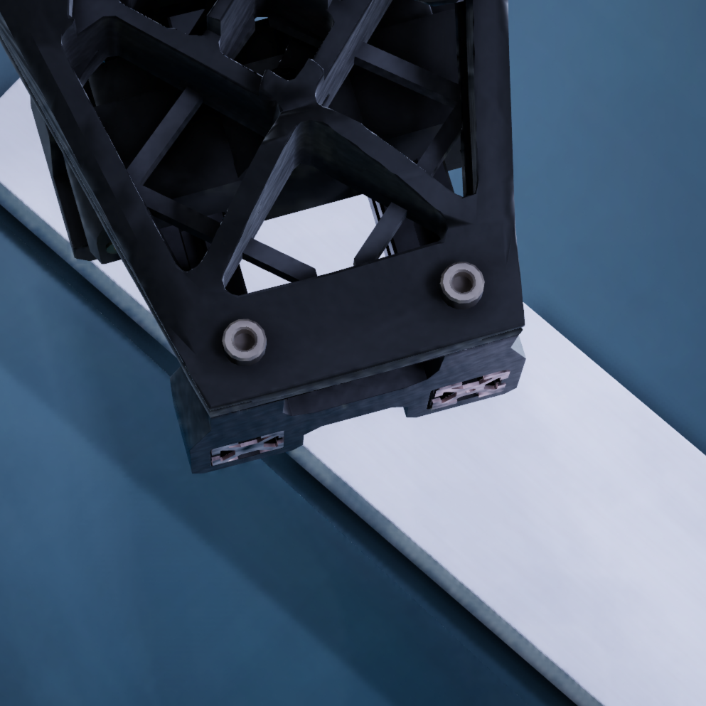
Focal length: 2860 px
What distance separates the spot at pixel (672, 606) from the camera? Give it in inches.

Approximately 18.9in

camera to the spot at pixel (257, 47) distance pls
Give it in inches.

Approximately 14.7in

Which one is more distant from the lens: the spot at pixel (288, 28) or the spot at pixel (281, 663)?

The spot at pixel (281, 663)

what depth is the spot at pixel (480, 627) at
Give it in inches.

Approximately 19.4in

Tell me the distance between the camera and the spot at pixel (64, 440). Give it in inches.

Approximately 19.6in

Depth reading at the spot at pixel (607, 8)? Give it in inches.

Approximately 20.7in

